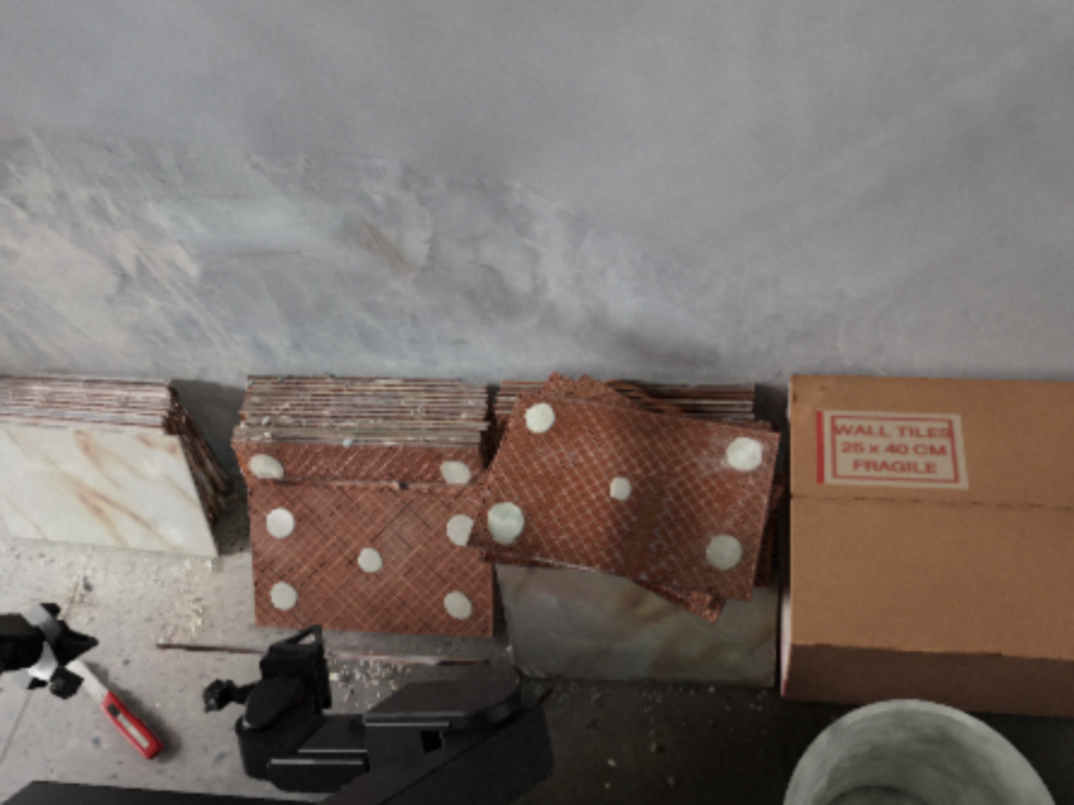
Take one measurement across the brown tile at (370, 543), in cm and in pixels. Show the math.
Actual span ≈ 24.9 cm
Edge pixels: (368, 631), (373, 481)
Span in pixels = sqrt((373 - 368)^2 + (631 - 481)^2) = 150 px
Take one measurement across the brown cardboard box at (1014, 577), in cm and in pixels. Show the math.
Actual span ≈ 47.4 cm
Edge pixels: (1010, 713), (1020, 379)
Span in pixels = sqrt((1020 - 1010)^2 + (713 - 379)^2) = 334 px
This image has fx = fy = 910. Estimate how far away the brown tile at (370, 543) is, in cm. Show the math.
Depth = focal length * actual span / span in pixels = 910 * 24.9 / 150 = 151.1 cm
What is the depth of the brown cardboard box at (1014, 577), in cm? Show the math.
Depth = focal length * actual span / span in pixels = 910 * 47.4 / 334 = 129.1 cm
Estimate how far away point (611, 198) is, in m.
1.101
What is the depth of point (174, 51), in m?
0.959
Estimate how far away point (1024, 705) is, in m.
1.297
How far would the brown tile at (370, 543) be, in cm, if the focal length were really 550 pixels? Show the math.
Depth = focal length * actual span / span in pixels = 550 * 24.9 / 150 = 91.3 cm
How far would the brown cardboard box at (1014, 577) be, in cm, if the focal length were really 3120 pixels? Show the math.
Depth = focal length * actual span / span in pixels = 3120 * 47.4 / 334 = 442.8 cm
